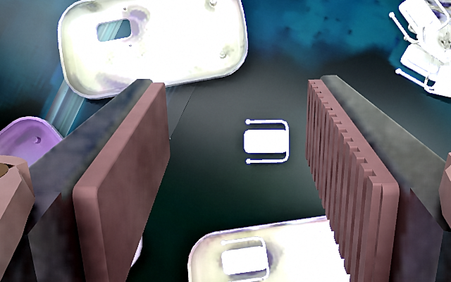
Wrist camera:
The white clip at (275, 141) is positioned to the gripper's right.
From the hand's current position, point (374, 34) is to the right.
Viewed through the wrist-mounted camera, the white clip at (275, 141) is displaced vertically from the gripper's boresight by 4.0cm down.
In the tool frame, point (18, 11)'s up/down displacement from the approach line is 1.4cm up.
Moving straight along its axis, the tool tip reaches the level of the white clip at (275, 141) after 9.1cm.
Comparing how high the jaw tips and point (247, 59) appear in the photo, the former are lower.
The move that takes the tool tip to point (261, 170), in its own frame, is 1.2cm right, 5.4cm down and 8.9cm forward.
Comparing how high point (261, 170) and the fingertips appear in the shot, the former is lower.
